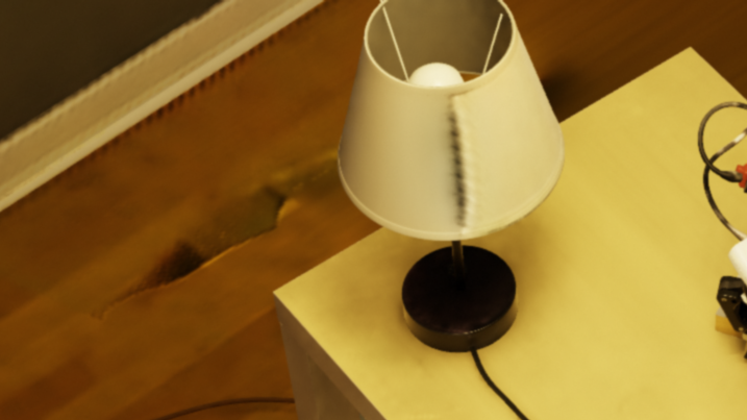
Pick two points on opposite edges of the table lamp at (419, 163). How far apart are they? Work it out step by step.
Real size ≈ 21.2 cm
Endpoints: (338, 145), (549, 193)
Apparent size = sqrt((549 - 338)^2 + (193 - 145)^2) = 216 px
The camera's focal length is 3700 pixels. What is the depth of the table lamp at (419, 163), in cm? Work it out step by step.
Depth = focal length * real size / apparent size = 3700 * 21.2 / 216 = 363.1 cm
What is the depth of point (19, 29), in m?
5.260
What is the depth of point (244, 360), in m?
5.202
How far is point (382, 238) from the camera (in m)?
3.913
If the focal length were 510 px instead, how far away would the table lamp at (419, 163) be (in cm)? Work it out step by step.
Depth = focal length * real size / apparent size = 510 * 21.2 / 216 = 50.1 cm
